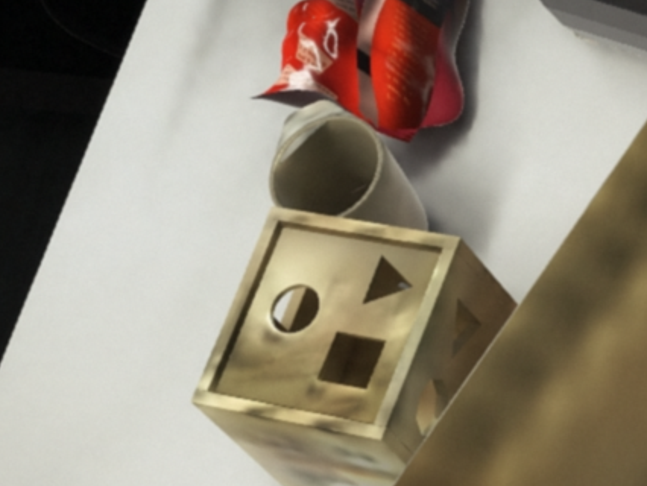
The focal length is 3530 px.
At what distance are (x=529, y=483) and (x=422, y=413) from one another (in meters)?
0.222

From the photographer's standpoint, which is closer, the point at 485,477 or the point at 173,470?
the point at 485,477

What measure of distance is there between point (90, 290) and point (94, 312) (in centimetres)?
1.8

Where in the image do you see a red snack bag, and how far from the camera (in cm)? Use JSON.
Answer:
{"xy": [354, 9], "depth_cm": 238.1}

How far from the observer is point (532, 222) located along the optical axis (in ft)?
7.653

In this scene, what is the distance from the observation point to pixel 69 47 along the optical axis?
3314mm

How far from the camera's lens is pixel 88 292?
2463 mm

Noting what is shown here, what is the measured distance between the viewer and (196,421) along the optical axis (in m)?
2.373

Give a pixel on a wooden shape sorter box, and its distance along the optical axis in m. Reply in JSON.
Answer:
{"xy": [445, 360], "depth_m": 2.183}

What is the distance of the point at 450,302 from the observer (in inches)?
85.74

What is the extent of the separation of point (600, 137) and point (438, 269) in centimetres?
22.1

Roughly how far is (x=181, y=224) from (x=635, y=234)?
0.438m

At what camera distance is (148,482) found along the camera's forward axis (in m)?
2.367

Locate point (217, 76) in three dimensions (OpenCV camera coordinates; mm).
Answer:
(-75, -118, 2504)

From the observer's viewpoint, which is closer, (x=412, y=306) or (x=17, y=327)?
(x=412, y=306)

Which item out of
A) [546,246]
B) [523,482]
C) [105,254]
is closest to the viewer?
[523,482]

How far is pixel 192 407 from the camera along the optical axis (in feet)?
7.809

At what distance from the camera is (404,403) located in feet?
7.049

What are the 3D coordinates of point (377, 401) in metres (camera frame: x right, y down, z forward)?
(0.033, 0.097, 2.151)
